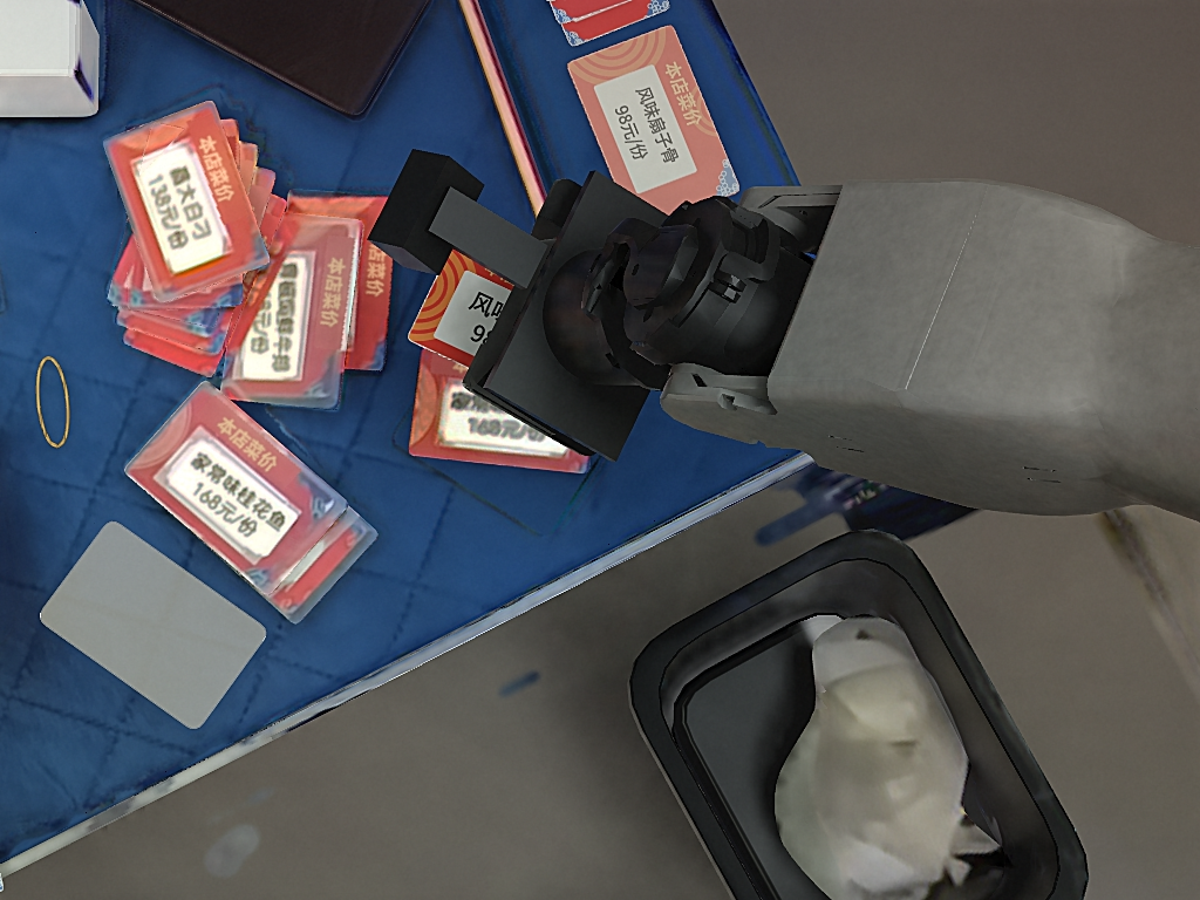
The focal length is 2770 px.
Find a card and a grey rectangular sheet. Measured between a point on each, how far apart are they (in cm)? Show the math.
Card: pixel (297, 340), depth ≈ 134.5 cm
Grey rectangular sheet: pixel (192, 626), depth ≈ 132.5 cm
Offset across the image ≈ 14.6 cm
Depth offset = 134.5 - 132.5 = 2.0 cm
Total distance = sqrt(offset across the image^2 + depth offset^2) = sqrt(14.6^2 + 2.0^2) = 14.7 cm
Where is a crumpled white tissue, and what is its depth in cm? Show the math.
Position in the image: (902, 783)
Edges: (774, 813), (960, 742)
Apparent size = sqrt((960 - 774)^2 + (813 - 742)^2) = 199 px
Physical size ≈ 13.5 cm
Depth = focal length * physical size / apparent size = 2770 * 13.5 / 199 = 187.9 cm
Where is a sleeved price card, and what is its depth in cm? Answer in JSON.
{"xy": [298, 588], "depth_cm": 132.9}
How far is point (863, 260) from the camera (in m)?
0.977
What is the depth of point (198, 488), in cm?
133.1
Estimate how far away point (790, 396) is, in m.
0.974
